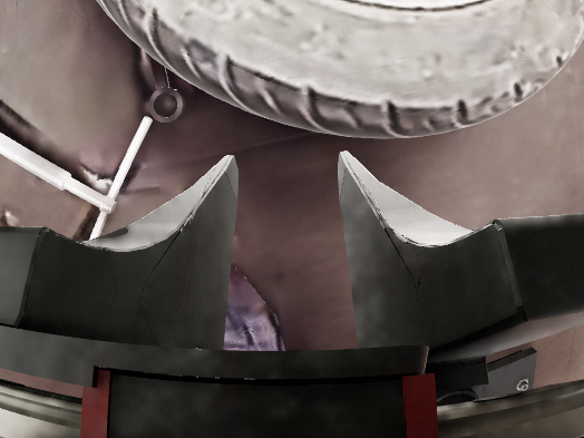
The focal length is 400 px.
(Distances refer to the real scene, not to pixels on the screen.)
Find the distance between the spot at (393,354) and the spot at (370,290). Estimated: 71 millimeters.
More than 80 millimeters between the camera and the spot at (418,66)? Yes.
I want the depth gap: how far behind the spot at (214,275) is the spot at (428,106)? It's 69 millimeters farther away.
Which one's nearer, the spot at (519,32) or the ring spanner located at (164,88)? The spot at (519,32), by the look of it.
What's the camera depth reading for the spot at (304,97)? Depth: 179 millimeters.
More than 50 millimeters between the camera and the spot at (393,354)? No.
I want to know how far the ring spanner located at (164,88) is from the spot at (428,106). Approximately 180 millimeters.
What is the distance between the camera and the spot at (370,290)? I'd estimate 101 millimeters.
